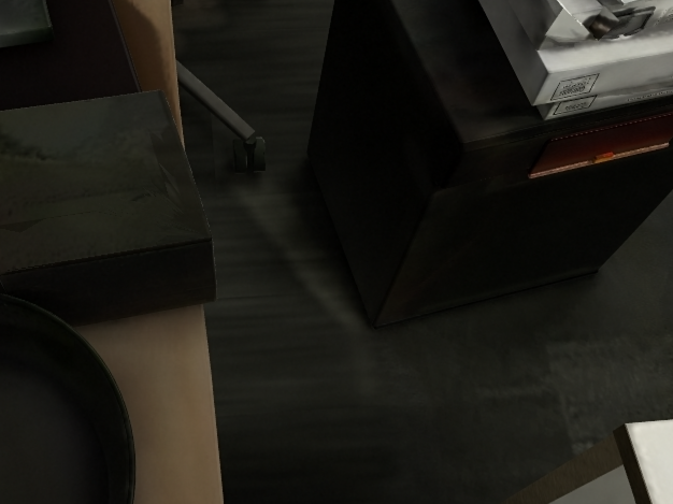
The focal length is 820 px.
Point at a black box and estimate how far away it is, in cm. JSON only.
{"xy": [58, 210], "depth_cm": 39.3}
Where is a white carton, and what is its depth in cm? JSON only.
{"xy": [650, 61], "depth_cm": 75.1}
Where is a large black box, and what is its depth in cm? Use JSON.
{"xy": [546, 205], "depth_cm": 103.0}
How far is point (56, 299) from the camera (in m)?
0.407
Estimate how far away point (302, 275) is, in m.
1.299
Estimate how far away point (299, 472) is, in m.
1.141
